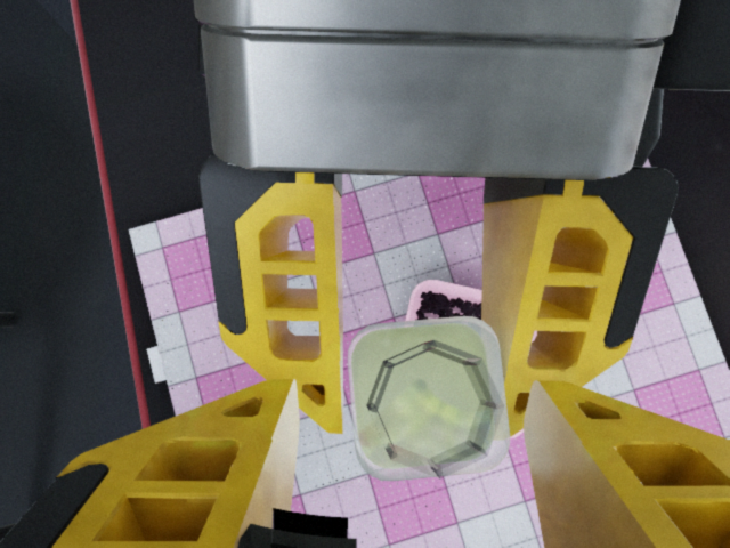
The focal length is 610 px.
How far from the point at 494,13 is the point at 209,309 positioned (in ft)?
0.685

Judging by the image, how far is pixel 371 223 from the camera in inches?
9.66

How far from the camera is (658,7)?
0.157 feet

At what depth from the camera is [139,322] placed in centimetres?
24.4

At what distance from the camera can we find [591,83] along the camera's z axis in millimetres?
51

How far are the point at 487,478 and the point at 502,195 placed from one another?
12.8cm

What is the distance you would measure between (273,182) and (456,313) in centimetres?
13.5

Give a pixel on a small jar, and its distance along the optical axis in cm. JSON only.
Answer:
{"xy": [419, 377], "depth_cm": 12.1}

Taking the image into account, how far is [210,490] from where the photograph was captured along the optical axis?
7.3 centimetres

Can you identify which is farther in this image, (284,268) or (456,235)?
(456,235)

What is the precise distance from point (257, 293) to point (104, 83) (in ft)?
0.595

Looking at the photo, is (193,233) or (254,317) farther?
(193,233)

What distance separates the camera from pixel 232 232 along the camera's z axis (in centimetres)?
11.9

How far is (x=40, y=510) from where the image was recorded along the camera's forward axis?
70 millimetres

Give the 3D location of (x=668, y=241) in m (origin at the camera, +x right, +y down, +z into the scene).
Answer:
(0.122, -0.013, 0.244)

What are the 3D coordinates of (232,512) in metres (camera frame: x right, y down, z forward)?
(-0.015, 0.027, 0.070)

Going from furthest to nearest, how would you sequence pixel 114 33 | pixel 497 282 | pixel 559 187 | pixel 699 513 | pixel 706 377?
pixel 114 33 → pixel 706 377 → pixel 497 282 → pixel 559 187 → pixel 699 513

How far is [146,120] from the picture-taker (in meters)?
0.256
